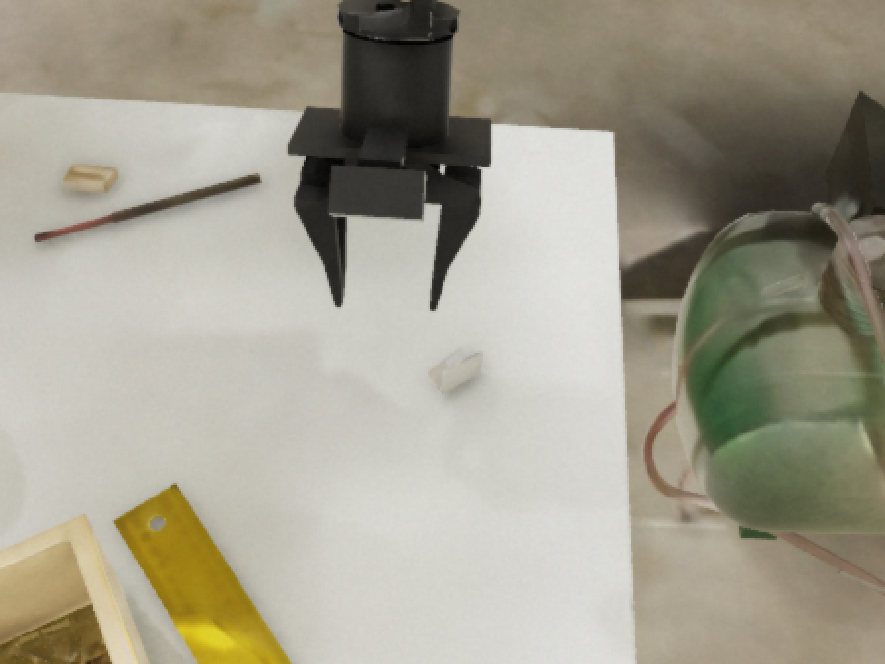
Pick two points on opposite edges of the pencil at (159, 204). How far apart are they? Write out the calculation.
True size: about 14.9 cm
Opposite edges: (35, 238), (259, 178)
Apparent size = sqrt((259 - 35)^2 + (238 - 178)^2) = 232 px
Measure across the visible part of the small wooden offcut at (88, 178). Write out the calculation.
True size: about 3.4 cm
Opposite edges: (65, 176), (118, 181)
Apparent size = sqrt((118 - 65)^2 + (181 - 176)^2) = 53 px
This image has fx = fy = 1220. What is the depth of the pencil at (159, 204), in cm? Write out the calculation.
Depth = focal length * true size / apparent size = 1220 * 14.9 / 232 = 78.4 cm
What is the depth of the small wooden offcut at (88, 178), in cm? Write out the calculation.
Depth = focal length * true size / apparent size = 1220 * 3.4 / 53 = 78.3 cm
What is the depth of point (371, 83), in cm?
60.6
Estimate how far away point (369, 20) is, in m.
0.58
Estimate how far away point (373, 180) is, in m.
0.55
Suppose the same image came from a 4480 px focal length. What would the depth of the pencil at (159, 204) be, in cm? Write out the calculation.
Depth = focal length * true size / apparent size = 4480 * 14.9 / 232 = 287.7 cm
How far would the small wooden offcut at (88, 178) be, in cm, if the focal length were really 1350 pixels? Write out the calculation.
Depth = focal length * true size / apparent size = 1350 * 3.4 / 53 = 86.6 cm
